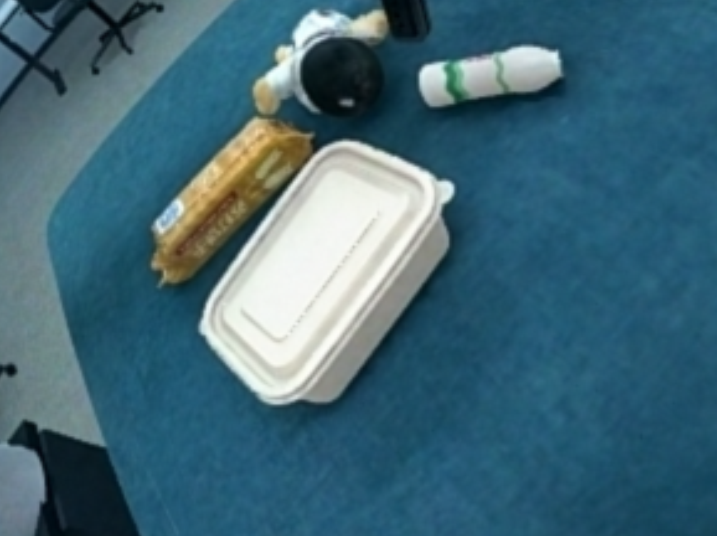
Operator: Any idea how wide the gold biscuit packet at pixel <207, 199> is, in inches?
Robot: 2.4 inches.
Operator: Find which of the gold biscuit packet at pixel <207, 199> and the beige rectangular container lid at pixel <313, 254> lies farther from the camera.
Robot: The gold biscuit packet.
Operator: Quick question, how long is the beige rectangular container lid at pixel <313, 254>, in inches?
Robot: 7.2 inches.
Operator: What's the biggest dimension of the gold biscuit packet at pixel <207, 199>, in inches?
Robot: 7.8 inches.
